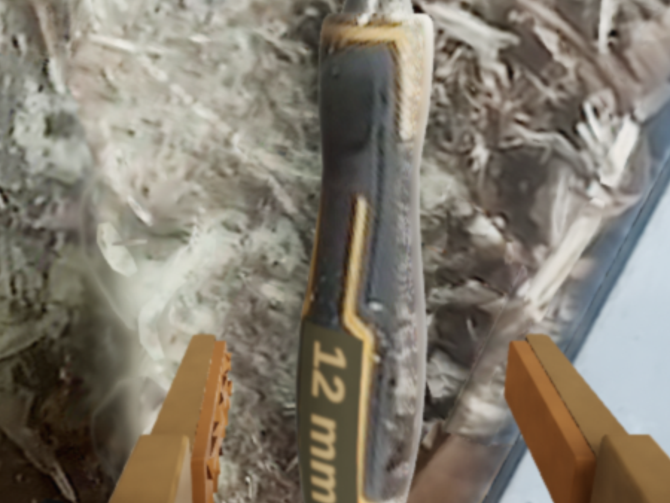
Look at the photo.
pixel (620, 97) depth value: 17.5 centimeters
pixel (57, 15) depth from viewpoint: 17.2 centimeters
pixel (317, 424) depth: 17.5 centimeters
